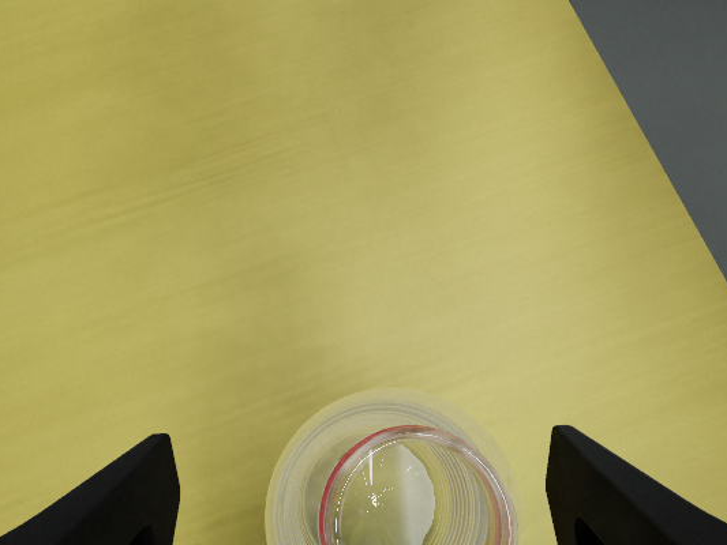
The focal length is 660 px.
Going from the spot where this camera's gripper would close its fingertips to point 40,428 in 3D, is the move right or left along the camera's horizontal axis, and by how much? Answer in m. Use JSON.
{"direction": "left", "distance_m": 0.158}

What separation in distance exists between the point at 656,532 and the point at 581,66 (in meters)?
0.346

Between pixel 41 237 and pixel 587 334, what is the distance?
11.36 inches

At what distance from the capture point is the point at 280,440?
0.313 m

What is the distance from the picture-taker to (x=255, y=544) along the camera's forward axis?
298mm

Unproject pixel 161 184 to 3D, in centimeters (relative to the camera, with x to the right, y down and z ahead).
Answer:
(-11.1, -4.8, 35.8)

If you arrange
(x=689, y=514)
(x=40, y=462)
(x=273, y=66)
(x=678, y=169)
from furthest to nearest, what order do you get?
(x=678, y=169) > (x=273, y=66) > (x=40, y=462) > (x=689, y=514)

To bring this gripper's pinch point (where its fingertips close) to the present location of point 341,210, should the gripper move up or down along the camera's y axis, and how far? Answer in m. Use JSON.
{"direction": "up", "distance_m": 0.065}

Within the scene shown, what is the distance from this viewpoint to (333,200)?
352 mm

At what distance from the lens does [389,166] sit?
1.173 feet

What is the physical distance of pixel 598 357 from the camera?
32.2 centimetres

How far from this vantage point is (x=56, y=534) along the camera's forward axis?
7.3cm

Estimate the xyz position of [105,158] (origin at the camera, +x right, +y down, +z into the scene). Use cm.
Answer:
(-14.4, -6.4, 36.4)

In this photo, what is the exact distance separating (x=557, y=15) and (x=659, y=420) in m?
0.232

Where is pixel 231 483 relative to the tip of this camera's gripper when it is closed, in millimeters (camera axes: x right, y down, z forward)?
(-62, 67, 194)

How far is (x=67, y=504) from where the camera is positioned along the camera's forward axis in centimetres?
8.1

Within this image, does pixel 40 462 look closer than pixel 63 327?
Yes

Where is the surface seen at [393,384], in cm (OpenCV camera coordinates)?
(1.4, 5.5, 32.0)

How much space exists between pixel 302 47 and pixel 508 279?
0.181 meters

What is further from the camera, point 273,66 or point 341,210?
point 273,66

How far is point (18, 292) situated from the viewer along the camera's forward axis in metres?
0.340

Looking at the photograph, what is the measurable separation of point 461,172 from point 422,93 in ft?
0.176

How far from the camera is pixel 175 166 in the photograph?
1.185 ft

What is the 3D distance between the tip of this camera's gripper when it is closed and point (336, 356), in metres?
0.213

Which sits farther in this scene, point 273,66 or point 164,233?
point 273,66

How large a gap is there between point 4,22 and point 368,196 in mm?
253

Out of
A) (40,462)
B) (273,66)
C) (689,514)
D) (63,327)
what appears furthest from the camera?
(273,66)
